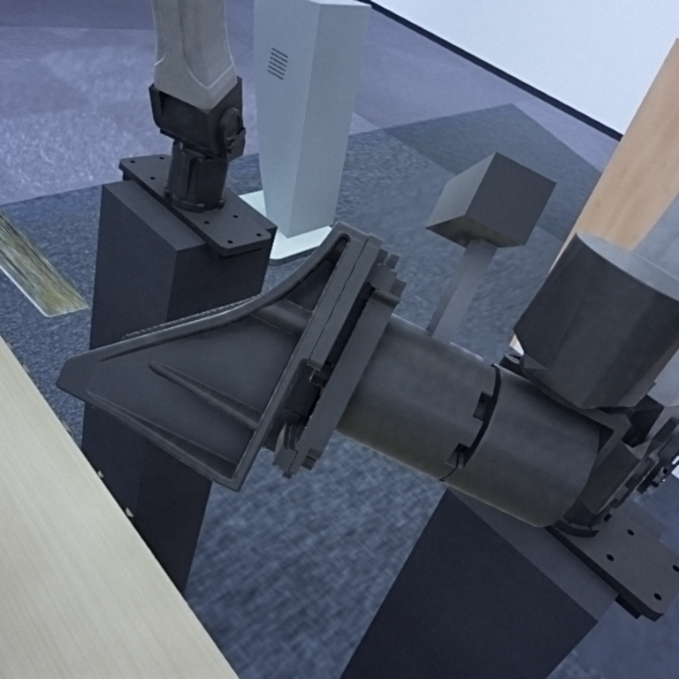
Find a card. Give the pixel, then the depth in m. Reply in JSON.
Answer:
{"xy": [25, 270], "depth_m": 0.282}

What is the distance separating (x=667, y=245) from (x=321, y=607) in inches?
44.19

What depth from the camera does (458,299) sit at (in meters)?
0.289

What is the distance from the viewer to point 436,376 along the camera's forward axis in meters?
0.277

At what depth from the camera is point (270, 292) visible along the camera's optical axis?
0.783 ft

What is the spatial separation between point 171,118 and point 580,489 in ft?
1.811

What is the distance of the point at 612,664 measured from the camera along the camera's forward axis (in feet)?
4.485

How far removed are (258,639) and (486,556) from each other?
79.6 cm

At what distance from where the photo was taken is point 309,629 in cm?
124.8

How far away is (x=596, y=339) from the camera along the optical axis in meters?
0.256

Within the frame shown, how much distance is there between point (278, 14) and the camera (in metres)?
1.999

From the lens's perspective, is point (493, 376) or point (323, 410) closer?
point (323, 410)

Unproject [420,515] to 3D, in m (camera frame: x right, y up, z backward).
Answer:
(0.178, -0.389, -1.529)

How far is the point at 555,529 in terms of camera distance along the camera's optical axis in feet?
1.738

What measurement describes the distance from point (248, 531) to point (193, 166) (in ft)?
2.811

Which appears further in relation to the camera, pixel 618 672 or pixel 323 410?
pixel 618 672

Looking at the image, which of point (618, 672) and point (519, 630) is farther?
point (618, 672)

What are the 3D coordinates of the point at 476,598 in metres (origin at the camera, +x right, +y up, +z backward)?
(0.110, -0.210, -0.560)
